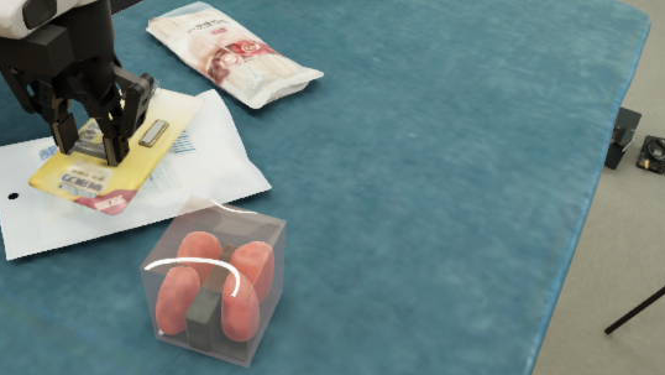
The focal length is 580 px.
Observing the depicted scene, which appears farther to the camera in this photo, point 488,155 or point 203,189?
point 488,155

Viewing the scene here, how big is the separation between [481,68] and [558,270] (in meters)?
0.374

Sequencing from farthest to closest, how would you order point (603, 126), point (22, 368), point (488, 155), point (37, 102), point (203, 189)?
point (603, 126)
point (488, 155)
point (203, 189)
point (37, 102)
point (22, 368)

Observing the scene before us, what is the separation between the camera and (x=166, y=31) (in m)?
0.802

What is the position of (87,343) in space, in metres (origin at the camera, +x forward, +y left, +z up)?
(0.484, 0.201, -0.128)

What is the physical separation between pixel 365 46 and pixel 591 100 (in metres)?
0.337

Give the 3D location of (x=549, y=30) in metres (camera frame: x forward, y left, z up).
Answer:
(0.961, -0.365, 0.264)

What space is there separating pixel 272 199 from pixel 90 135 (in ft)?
0.633

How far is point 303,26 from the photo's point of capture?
89.2 cm

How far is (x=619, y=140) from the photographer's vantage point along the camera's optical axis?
1856 mm

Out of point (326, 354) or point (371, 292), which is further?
point (371, 292)

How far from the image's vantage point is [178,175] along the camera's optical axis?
599mm

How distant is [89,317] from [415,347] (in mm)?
281

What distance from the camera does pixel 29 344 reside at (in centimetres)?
47.9

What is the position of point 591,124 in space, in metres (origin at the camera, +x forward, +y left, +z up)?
(0.774, -0.352, 0.086)

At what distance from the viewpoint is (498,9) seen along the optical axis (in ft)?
3.279

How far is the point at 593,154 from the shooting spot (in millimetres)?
727

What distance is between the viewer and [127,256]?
55.0cm

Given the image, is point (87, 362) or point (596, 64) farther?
point (596, 64)

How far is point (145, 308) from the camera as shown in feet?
1.679

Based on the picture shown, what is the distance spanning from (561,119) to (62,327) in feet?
2.106

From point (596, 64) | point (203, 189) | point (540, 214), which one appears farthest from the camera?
point (596, 64)

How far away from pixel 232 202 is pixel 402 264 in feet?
0.617
